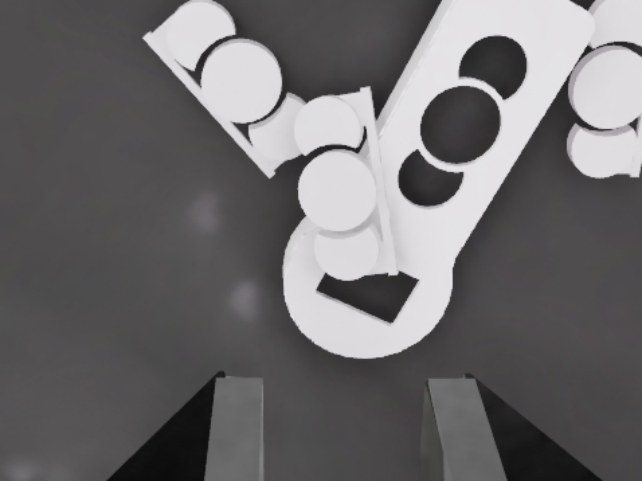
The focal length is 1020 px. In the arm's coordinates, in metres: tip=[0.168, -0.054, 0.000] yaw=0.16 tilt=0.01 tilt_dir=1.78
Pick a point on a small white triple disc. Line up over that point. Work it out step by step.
Small white triple disc: at (595, 92)
Going straight down, the gripper lands at: (334, 371)
Gap right in the image: about 0.034 m
Gap up in the image: about 0.044 m
Image right, in the arm's axes = (cos(yaw), sin(yaw)) = (cos(0.16), sin(0.16)) = (0.987, 0.159)
Image up, in the arm's axes = (-sin(yaw), cos(yaw)) = (-0.159, 0.987)
Move = gap right * image right + gap up * image up = 0.034 * (0.987, 0.159) + 0.044 * (-0.159, 0.987) = (0.027, 0.049) m
New position = tip + move = (0.168, -0.054) + (0.027, 0.049) = (0.195, -0.005) m
Distance to move = sqrt(0.027^2 + 0.049^2) = 0.056 m
Lined up before moving (within 0.02 m)? 0.056 >= 0.02, so no
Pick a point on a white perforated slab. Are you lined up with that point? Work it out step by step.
White perforated slab: at (325, 317)
Going straight down, the gripper lands at: (334, 371)
Gap right in the image: about -0.002 m
Gap up in the image: about 0.012 m
Image right, in the arm's axes = (cos(yaw), sin(yaw)) = (cos(0.16), sin(0.16)) = (0.987, 0.159)
Image up, in the arm's axes = (-sin(yaw), cos(yaw)) = (-0.159, 0.987)
Move = gap right * image right + gap up * image up = -0.002 * (0.987, 0.159) + 0.012 * (-0.159, 0.987) = (-0.004, 0.012) m
New position = tip + move = (0.168, -0.054) + (-0.004, 0.012) = (0.164, -0.042) m
Distance to move = sqrt((-0.004)^2 + 0.012^2) = 0.013 m
Lined up (within 0.02 m)? 0.013 < 0.02, so yes
